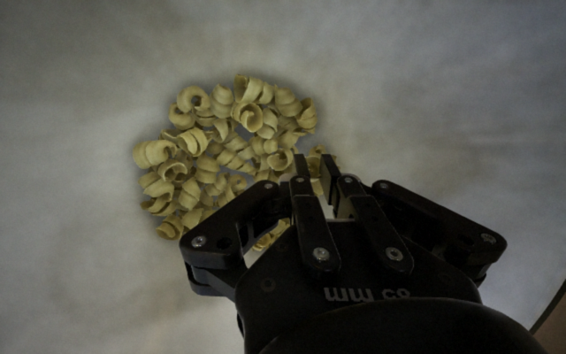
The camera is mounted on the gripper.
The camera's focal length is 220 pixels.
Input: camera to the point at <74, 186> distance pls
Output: I'd estimate 14.2 centimetres.
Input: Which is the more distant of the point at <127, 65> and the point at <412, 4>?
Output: It would be the point at <127, 65>.
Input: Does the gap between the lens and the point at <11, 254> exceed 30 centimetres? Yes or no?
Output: no
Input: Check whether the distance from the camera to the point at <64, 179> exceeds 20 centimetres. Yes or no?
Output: no
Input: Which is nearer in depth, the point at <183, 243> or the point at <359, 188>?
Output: the point at <183, 243>
